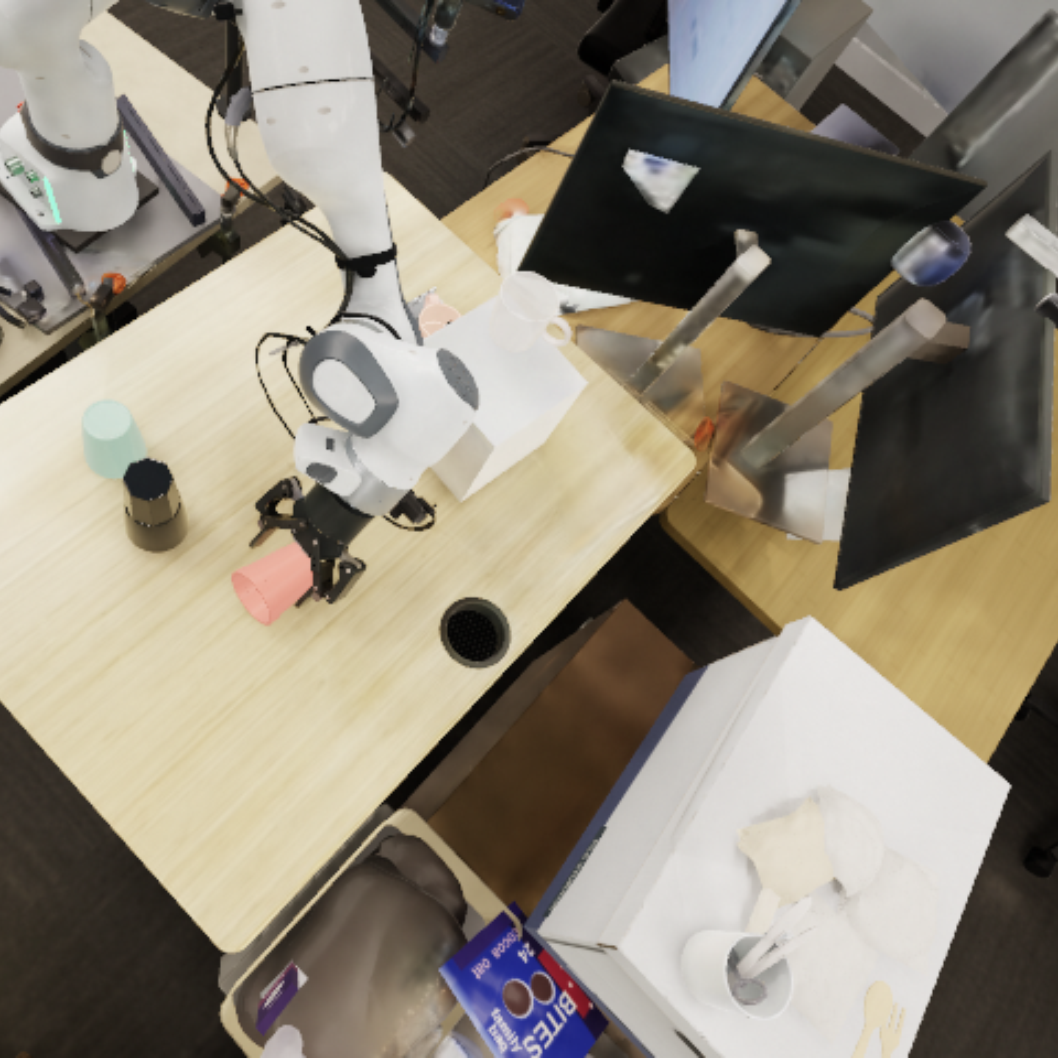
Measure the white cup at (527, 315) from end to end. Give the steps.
Actual span ~ 8.8 cm
Endpoints: (521, 271), (532, 345)
Span in pixels = sqrt((532 - 521)**2 + (345 - 271)**2) = 75 px
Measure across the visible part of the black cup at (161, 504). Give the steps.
Actual span ~ 7.0 cm
Endpoints: (123, 504), (185, 504)
Span in pixels = 185 - 123 = 62 px
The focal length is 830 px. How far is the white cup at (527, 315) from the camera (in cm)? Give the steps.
Depth = focal length * actual span / span in pixels = 830 * 8.8 / 75 = 97.4 cm
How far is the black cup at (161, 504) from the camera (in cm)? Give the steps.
Depth = focal length * actual span / span in pixels = 830 * 7.0 / 62 = 93.7 cm
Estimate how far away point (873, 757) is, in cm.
98.3
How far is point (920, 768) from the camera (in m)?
0.992
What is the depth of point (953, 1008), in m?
1.904
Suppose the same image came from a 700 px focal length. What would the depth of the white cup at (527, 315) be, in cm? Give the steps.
Depth = focal length * actual span / span in pixels = 700 * 8.8 / 75 = 82.1 cm
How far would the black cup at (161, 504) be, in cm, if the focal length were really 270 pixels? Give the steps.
Depth = focal length * actual span / span in pixels = 270 * 7.0 / 62 = 30.5 cm
